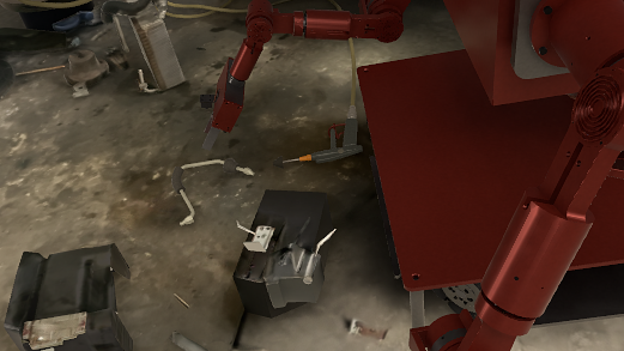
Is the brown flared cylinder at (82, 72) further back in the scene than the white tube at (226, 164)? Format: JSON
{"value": true}
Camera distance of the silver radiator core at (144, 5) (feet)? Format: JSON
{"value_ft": 5.6}
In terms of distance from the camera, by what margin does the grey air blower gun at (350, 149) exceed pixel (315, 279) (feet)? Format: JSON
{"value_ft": 1.3}
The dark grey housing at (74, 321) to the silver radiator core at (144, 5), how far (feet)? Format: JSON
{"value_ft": 3.0}
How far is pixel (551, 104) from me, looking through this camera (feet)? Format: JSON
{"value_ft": 3.7}
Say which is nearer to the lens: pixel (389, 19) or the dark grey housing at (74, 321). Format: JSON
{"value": "dark grey housing at (74, 321)"}
